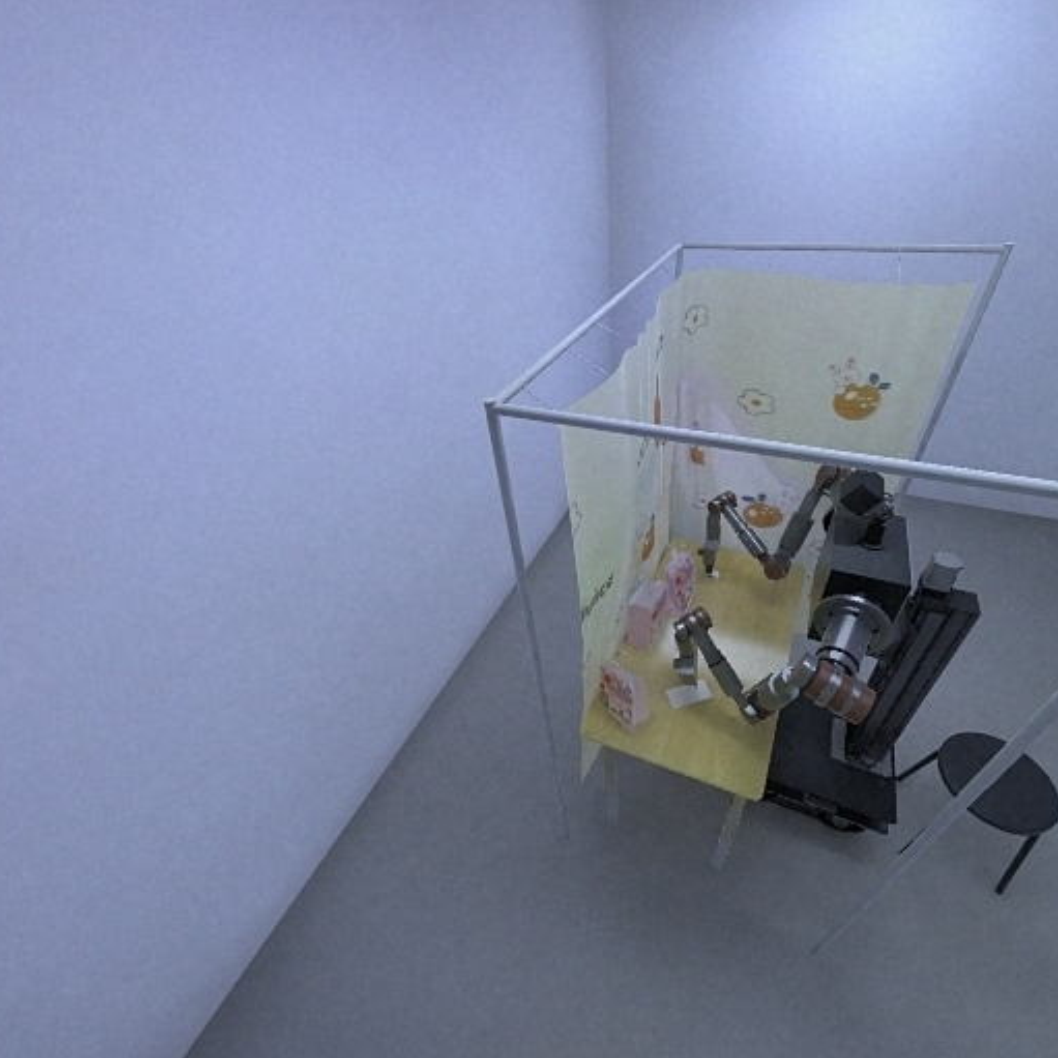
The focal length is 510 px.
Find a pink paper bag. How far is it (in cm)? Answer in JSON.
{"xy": [615, 694], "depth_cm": 154.1}
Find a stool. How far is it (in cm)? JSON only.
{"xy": [1025, 804], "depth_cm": 160.6}
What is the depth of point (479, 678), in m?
2.638
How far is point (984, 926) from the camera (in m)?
1.731
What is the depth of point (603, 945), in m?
1.761
